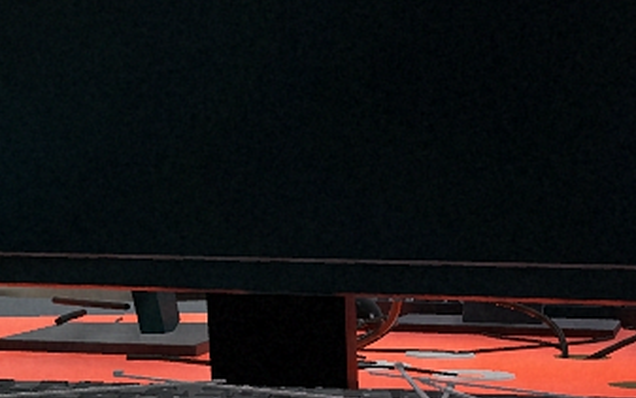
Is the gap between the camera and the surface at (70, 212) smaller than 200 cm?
yes
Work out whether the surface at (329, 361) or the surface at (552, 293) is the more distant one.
The surface at (329, 361), it's more distant.
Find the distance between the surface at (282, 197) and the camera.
About 68.6 cm.
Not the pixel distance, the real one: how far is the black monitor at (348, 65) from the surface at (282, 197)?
Close to 7.7 cm.
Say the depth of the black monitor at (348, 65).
About 69.3 cm.
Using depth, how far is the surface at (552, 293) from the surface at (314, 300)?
Around 17.1 cm.
